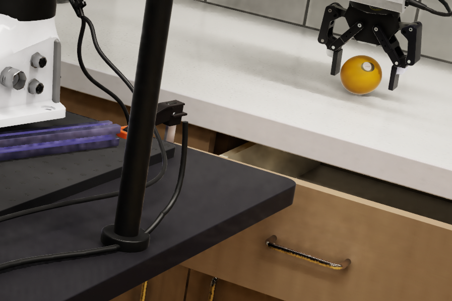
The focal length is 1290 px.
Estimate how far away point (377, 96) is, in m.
1.91
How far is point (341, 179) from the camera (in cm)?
205.2
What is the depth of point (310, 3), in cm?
231.1
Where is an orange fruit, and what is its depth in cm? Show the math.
Pixel: (359, 74)
Edges: (340, 74), (381, 74)
Apparent span = 381 - 340 = 41 px
Physical span ≈ 6.1 cm
Depth = focal length · physical span / apparent span = 1290 · 6.1 / 41 = 191.9 cm
